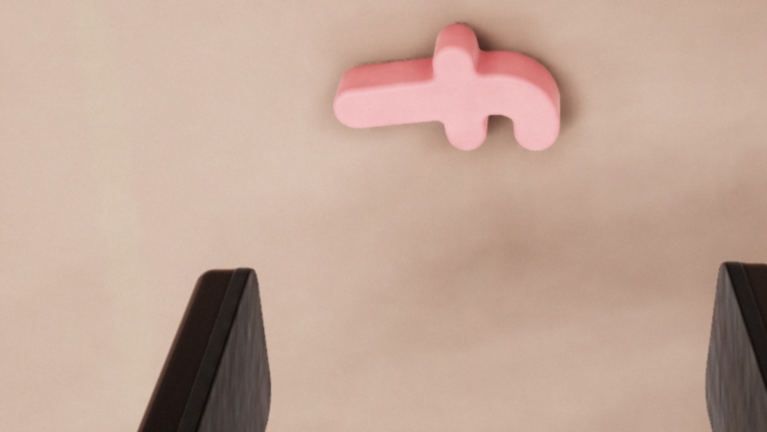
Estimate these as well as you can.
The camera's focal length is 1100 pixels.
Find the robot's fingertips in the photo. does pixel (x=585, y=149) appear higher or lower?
higher

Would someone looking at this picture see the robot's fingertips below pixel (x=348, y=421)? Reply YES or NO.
NO

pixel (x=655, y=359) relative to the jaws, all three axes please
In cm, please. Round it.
3 centimetres to the right, 5 centimetres down and 5 centimetres forward

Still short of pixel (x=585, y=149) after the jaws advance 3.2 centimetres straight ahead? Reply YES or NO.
YES

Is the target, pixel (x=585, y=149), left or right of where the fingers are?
right

